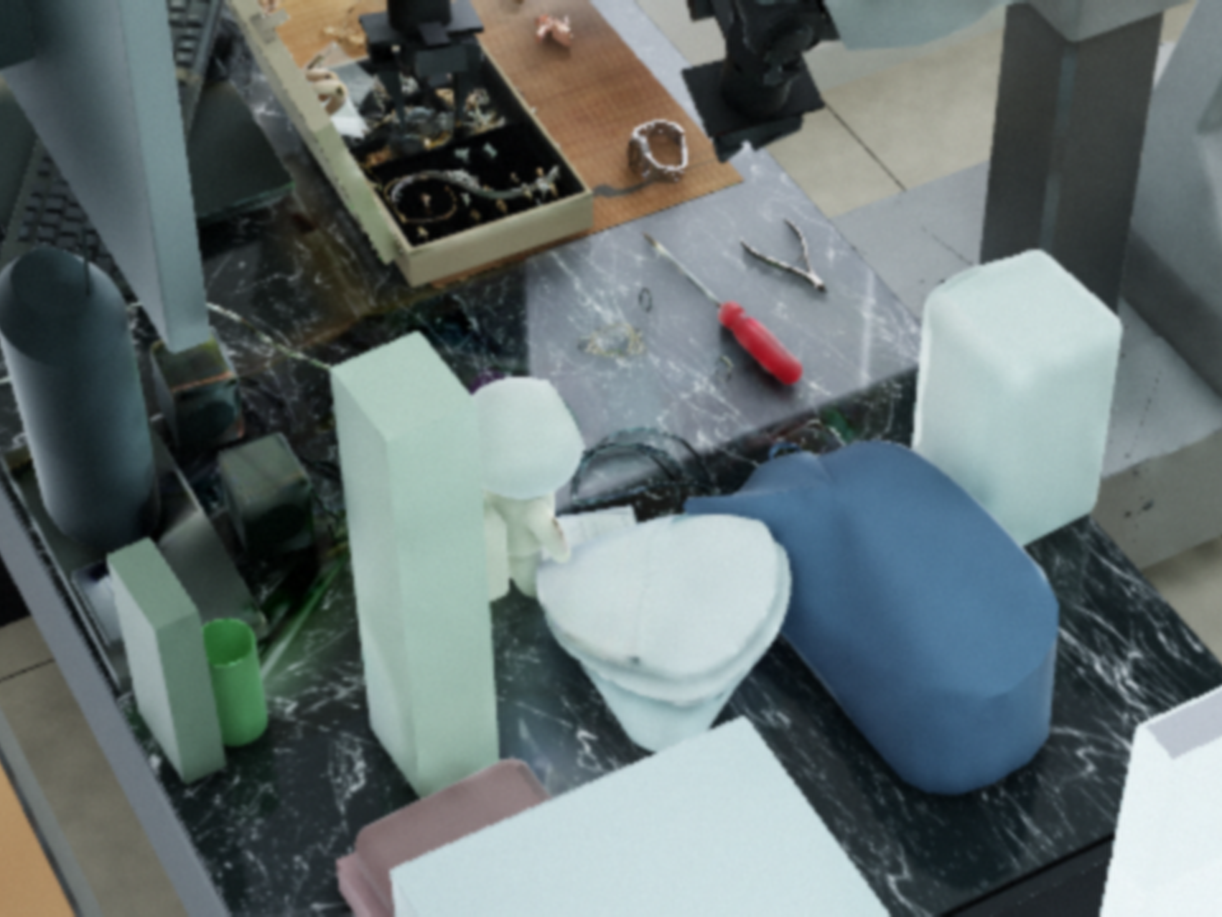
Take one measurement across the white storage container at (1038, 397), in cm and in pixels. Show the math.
True size ≈ 14.9 cm
Edges: (919, 381), (1109, 408)
Size in pixels = √((1109 − 919)² + (408 − 381)²) = 192 px
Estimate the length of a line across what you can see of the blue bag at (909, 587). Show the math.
True size ≈ 18.3 cm
Edges: (809, 668), (996, 519)
Size in pixels = √((996 − 809)² + (668 − 519)²) = 239 px
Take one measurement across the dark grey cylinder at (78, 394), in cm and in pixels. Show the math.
True size ≈ 9.9 cm
Edges: (20, 410), (139, 378)
Size in pixels = √((139 − 20)² + (410 − 378)²) = 123 px
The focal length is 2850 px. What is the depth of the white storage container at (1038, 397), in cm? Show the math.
Distance = focal length × true size ÷ size in pixels = 2850 × 14.9 ÷ 192 = 221.2 cm
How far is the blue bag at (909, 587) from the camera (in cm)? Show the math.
Distance = focal length × true size ÷ size in pixels = 2850 × 18.3 ÷ 239 = 218.2 cm
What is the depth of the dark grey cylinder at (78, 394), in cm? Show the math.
Distance = focal length × true size ÷ size in pixels = 2850 × 9.9 ÷ 123 = 229.4 cm
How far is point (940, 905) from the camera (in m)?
2.047
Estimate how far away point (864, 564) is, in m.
2.132
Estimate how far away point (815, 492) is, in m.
2.183
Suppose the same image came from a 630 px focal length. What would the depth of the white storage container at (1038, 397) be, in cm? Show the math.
Distance = focal length × true size ÷ size in pixels = 630 × 14.9 ÷ 192 = 48.9 cm
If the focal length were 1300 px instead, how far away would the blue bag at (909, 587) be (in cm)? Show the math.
Distance = focal length × true size ÷ size in pixels = 1300 × 18.3 ÷ 239 = 99.5 cm
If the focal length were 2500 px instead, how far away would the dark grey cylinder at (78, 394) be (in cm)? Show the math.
Distance = focal length × true size ÷ size in pixels = 2500 × 9.9 ÷ 123 = 201.2 cm
